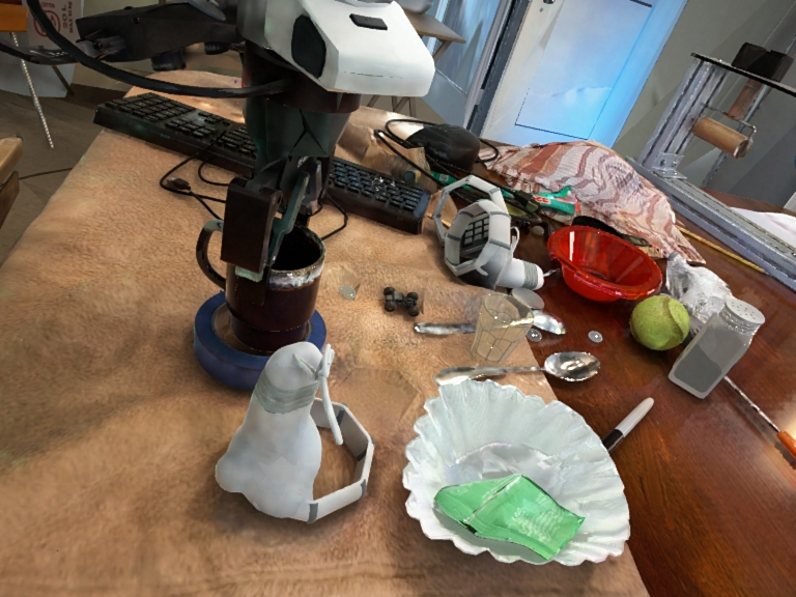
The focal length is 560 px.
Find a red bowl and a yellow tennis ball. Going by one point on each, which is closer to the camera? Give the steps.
Red bowl: at (590, 256), depth ≈ 78.0 cm
Yellow tennis ball: at (651, 322), depth ≈ 63.7 cm
Comparison: 63.7 < 78.0
Answer: yellow tennis ball
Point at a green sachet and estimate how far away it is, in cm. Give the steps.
Pixel: (522, 499)
Edges: (466, 482), (561, 548)
Apparent size = sqrt((561 - 466)^2 + (548 - 482)^2) = 116 px
Real size ≈ 7.6 cm
Distance = focal length * real size / apparent size = 560 * 7.6 / 116 = 36.7 cm
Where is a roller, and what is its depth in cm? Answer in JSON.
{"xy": [712, 129], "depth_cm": 107.6}
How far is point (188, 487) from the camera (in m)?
0.358
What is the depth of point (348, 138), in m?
0.879
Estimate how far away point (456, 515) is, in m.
0.371
